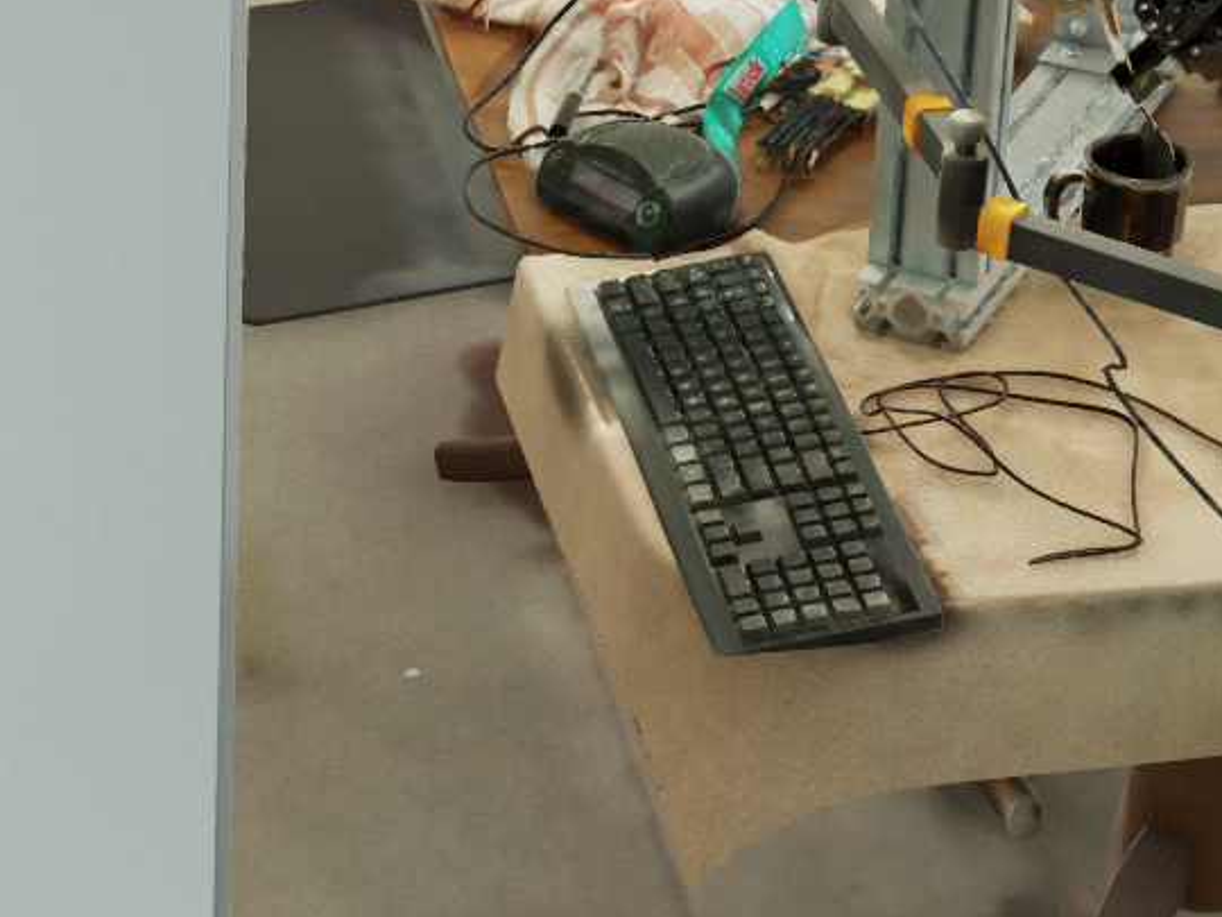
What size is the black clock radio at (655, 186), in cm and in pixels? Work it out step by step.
Real span ≈ 13.2 cm
Opposite edges: (564, 138), (726, 224)
Span in pixels = √((726 − 564)² + (224 − 138)²) = 183 px
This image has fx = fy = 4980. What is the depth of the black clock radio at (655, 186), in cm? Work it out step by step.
Distance from the camera = focal length × real span ÷ span in pixels = 4980 × 13.2 ÷ 183 = 359.2 cm
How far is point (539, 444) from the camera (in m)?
3.358
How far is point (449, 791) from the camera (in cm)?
419.5
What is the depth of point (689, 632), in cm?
309.9
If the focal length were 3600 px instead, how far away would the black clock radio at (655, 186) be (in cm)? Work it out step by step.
Distance from the camera = focal length × real span ÷ span in pixels = 3600 × 13.2 ÷ 183 = 259.7 cm
